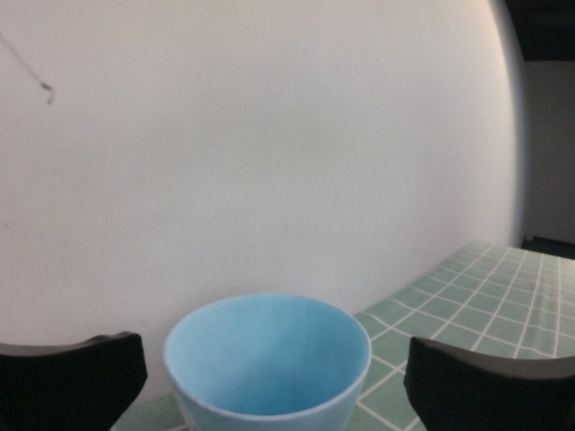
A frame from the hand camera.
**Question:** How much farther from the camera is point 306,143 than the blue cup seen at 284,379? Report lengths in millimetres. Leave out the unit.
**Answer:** 61

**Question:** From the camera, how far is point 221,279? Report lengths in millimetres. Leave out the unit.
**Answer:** 163

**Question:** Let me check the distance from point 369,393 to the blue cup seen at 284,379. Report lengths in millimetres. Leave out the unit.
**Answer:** 64

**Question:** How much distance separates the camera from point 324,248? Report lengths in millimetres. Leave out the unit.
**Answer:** 215

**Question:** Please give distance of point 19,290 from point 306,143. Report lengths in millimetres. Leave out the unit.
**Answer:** 200

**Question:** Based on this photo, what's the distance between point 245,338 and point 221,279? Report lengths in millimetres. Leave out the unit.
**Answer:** 47

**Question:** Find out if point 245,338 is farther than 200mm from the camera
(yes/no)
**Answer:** no

